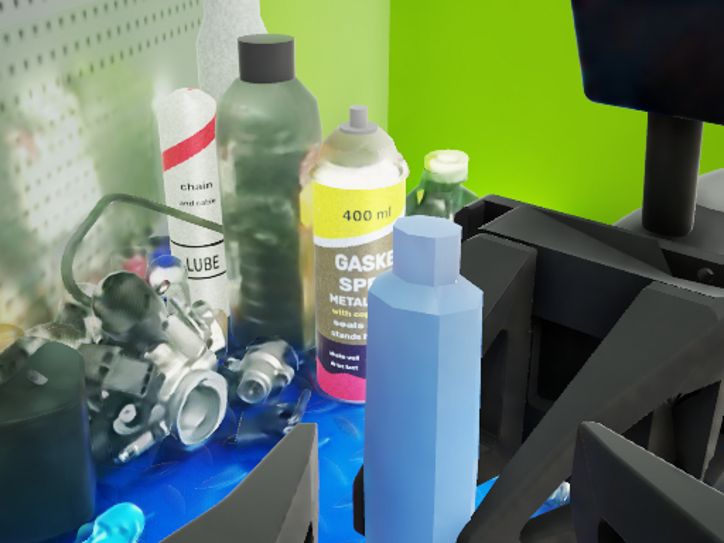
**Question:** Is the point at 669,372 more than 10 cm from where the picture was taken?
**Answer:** Yes

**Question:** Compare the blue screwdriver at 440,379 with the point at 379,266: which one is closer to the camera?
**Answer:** The blue screwdriver at 440,379

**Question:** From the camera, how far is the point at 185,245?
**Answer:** About 67.5 cm

